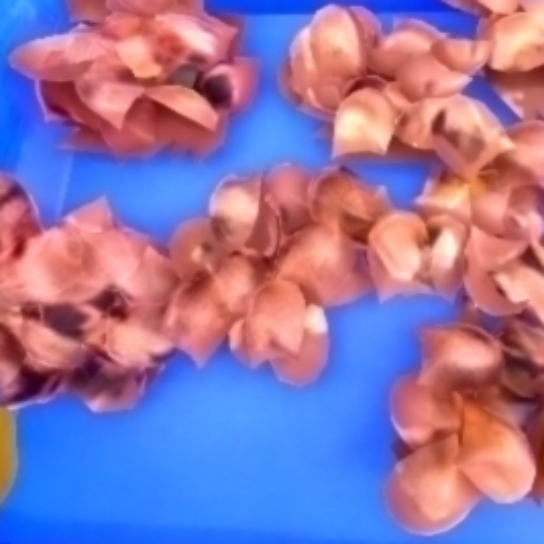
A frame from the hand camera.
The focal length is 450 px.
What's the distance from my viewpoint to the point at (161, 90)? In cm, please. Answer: Somewhere near 20.6 centimetres.
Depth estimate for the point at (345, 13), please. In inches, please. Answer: Approximately 6.9 inches.
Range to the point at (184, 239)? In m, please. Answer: About 0.201 metres.
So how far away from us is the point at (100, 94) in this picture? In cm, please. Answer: It's roughly 20.6 centimetres from the lens.
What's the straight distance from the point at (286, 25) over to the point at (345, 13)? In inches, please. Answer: About 2.3 inches.
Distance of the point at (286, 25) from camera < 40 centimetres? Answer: Yes.
